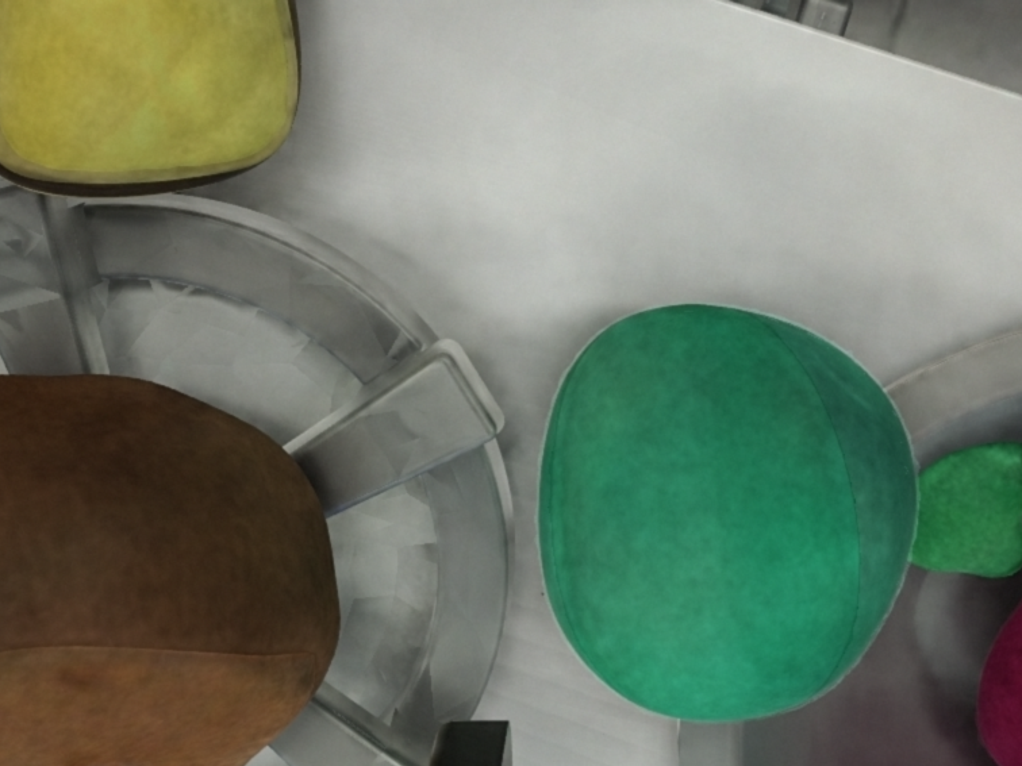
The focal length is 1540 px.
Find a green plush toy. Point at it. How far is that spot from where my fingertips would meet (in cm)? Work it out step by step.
Where the fingertips would meet: at (907, 740), depth ≈ 16.8 cm
Green plush toy: at (665, 564), depth ≈ 23.2 cm
Forward = object depth − fingertip depth = 23.2 − 16.8 = 6.4 cm
Right of the fingertips ≈ -2.4 cm
Down from the fingertips ≈ -1.4 cm
Distance = √(forward² + right² + down²) = √(6.4² + (-2.4)² + (-1.4)²) = 7.0 cm
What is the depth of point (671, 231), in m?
0.274
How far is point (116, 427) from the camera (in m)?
0.224
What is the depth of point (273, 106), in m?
0.234
